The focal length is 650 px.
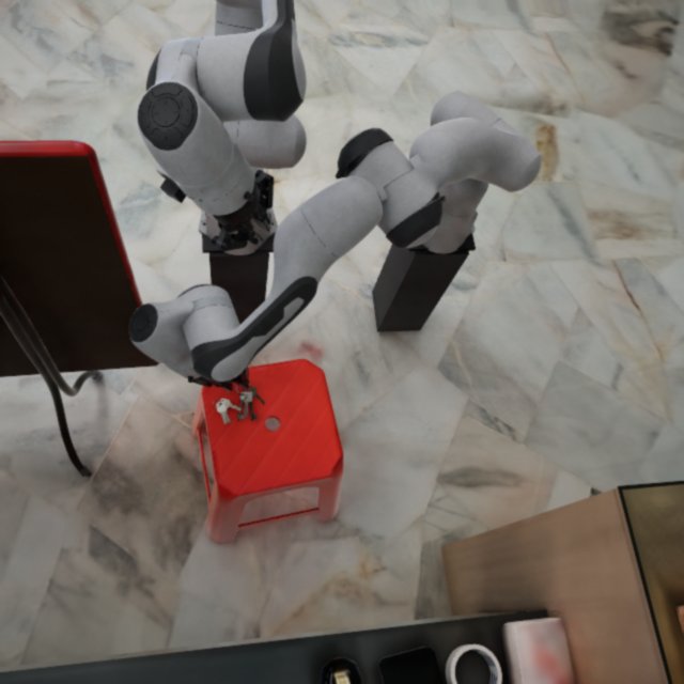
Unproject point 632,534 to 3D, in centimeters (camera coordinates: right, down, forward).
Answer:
(42.7, 28.4, 96.0)

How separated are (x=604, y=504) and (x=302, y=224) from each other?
2.154 feet

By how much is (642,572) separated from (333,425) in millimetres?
691

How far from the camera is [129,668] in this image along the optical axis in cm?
109.1

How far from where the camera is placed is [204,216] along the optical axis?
1547 millimetres

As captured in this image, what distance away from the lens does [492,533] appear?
1469 mm

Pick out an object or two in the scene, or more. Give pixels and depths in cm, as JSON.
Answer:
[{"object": "red plastic stool", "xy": [248, 465], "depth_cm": 138.0}, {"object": "white tape roll", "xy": [453, 658], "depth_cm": 113.9}]

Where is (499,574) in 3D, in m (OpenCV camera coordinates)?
(0.347, 0.512, 1.434)

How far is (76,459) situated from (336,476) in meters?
0.727

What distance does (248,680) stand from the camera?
3.641ft

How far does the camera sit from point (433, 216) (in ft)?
3.614

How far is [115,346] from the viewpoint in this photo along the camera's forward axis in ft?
4.838

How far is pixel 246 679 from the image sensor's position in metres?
1.110

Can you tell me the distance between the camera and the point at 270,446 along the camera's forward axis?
55.24 inches

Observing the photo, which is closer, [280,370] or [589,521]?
[589,521]

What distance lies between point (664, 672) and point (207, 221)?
1201 millimetres

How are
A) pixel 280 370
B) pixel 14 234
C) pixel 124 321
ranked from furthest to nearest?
pixel 280 370
pixel 124 321
pixel 14 234
